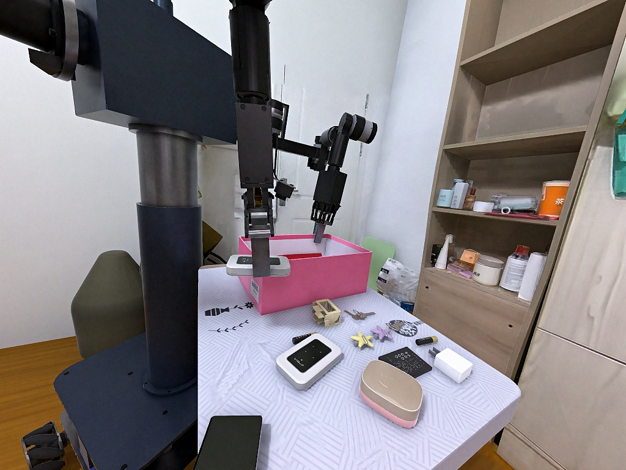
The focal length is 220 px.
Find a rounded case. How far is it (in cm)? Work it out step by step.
Position in the image: (403, 390)
Edges: (380, 413), (403, 371)
Size in the image = √((403 - 380)² + (413 - 371)²) = 48 px
Real size ≈ 5.9 cm
Depth = focal length · real size / size in the image = 220 · 5.9 / 48 = 27.0 cm
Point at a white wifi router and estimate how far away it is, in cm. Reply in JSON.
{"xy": [240, 262], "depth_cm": 31.8}
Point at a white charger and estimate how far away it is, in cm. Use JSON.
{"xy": [459, 365], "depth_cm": 31.4}
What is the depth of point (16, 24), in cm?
34.1
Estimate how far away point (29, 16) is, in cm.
34.4
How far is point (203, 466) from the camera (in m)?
0.176
